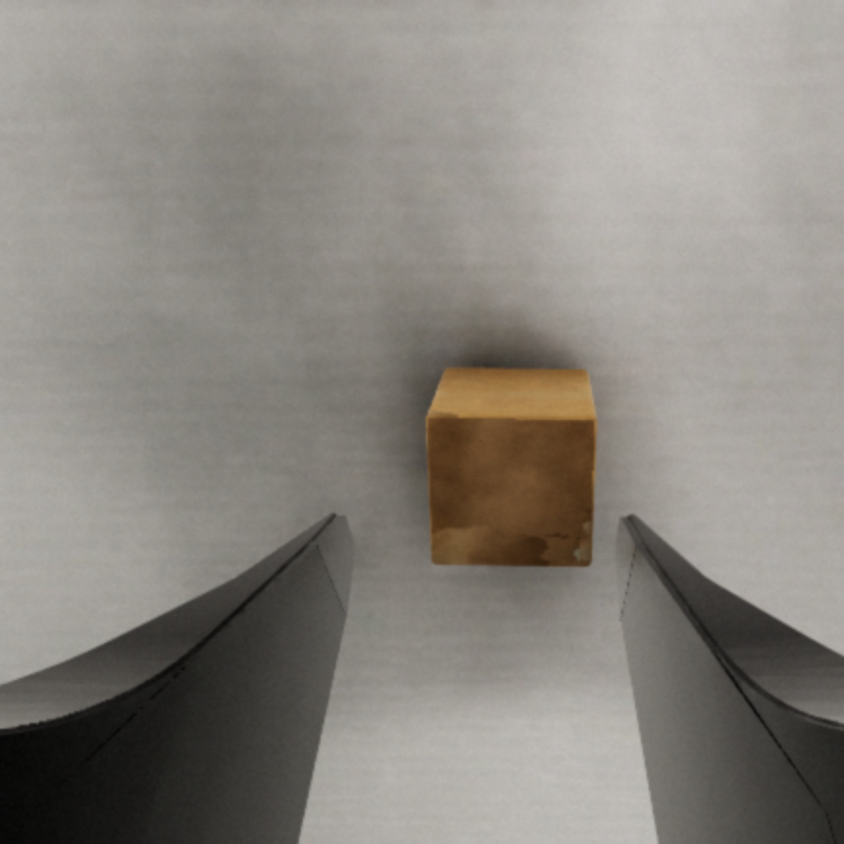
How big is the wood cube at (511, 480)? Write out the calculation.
Physical span ~ 3.8 cm
Edge pixels: (511, 369), (511, 566)
Span in pixels = 566 - 369 = 197 px
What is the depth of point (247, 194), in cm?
15.1
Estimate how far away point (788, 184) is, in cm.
14.9
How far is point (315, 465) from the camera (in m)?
0.17
